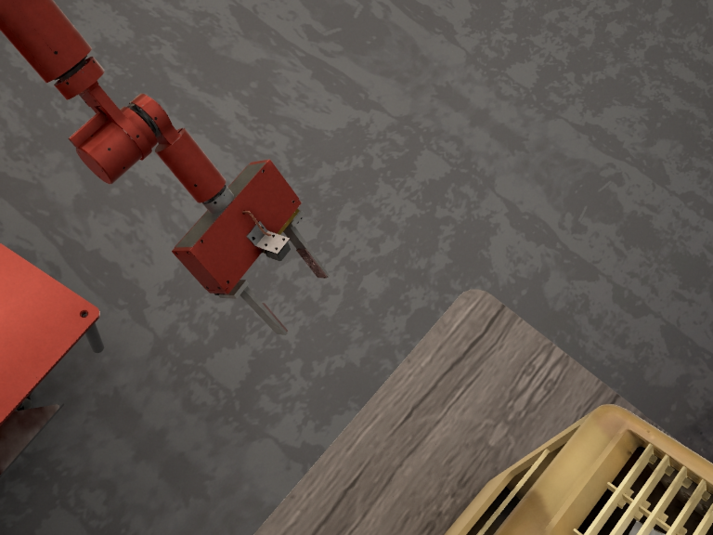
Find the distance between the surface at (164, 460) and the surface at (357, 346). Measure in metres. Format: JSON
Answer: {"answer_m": 0.41}
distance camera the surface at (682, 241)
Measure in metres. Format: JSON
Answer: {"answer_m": 1.67}
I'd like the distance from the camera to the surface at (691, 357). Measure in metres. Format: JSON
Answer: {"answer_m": 1.54}
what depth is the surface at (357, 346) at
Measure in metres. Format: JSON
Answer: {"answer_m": 1.44}
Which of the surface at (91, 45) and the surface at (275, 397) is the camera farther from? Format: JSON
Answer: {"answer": "surface at (91, 45)"}
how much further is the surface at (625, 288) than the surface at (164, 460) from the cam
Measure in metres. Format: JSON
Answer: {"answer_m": 0.31}
